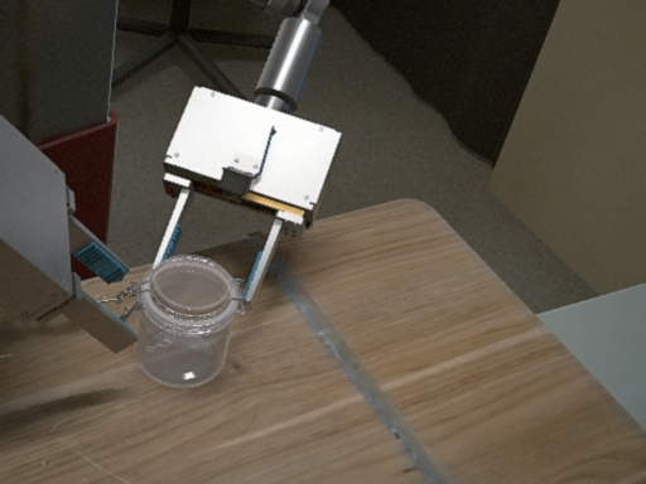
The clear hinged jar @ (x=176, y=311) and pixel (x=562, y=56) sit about 1.8 meters from each other.
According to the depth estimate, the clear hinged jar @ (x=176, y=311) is 0.8 meters from the camera.
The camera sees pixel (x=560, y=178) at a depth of 2.5 meters.
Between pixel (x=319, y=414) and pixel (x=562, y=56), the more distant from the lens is pixel (x=562, y=56).
